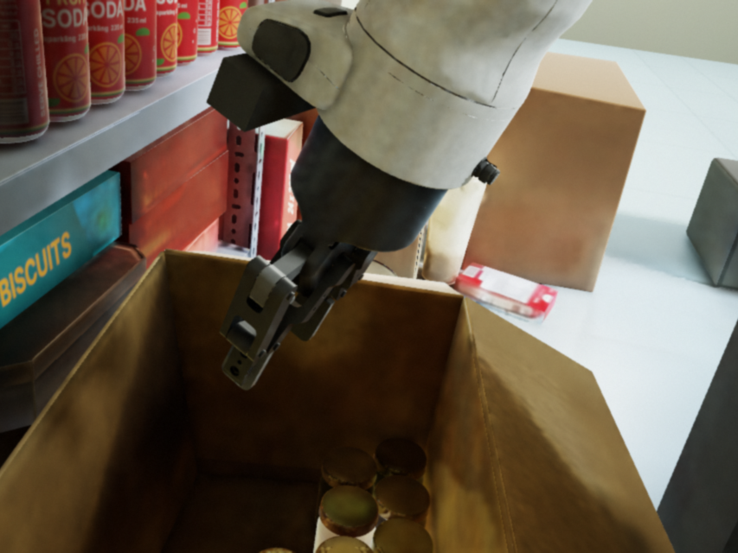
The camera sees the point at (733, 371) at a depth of 65.2 centimetres.
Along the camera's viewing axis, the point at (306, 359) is 66.3 centimetres out.
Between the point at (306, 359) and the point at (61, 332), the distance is 21.6 centimetres.
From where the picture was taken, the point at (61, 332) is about 54.1 centimetres away.
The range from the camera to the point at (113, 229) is 68.0 centimetres.
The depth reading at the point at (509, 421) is 49.0 centimetres.
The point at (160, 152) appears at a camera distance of 73.7 centimetres.
